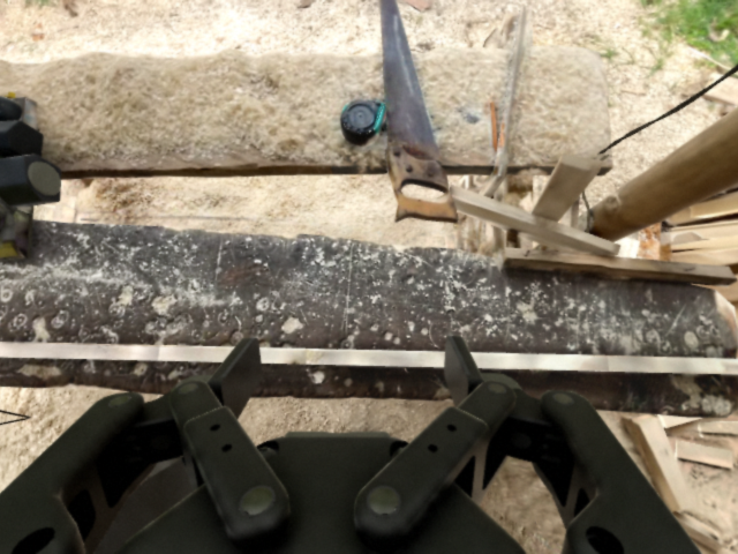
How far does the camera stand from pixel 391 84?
2.052ft

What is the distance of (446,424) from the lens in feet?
0.282

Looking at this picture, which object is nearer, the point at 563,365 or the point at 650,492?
the point at 650,492

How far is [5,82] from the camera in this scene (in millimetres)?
650

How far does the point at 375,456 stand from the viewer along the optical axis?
8.4cm

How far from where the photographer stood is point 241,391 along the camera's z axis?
133 mm

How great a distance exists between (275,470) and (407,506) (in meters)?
0.035

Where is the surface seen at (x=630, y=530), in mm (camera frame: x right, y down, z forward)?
(50, 49, 62)

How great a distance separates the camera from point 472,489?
88mm

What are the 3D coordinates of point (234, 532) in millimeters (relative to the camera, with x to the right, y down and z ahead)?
(-25, 48, 62)

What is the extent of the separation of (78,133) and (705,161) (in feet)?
3.365

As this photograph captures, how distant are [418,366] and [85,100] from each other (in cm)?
79.7

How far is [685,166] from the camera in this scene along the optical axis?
0.443 m

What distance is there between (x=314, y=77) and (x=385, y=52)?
0.150m

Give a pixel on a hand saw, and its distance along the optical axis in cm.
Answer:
(416, 132), 60.6 cm

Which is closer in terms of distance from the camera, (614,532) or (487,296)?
(614,532)

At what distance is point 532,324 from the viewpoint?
1.797 ft
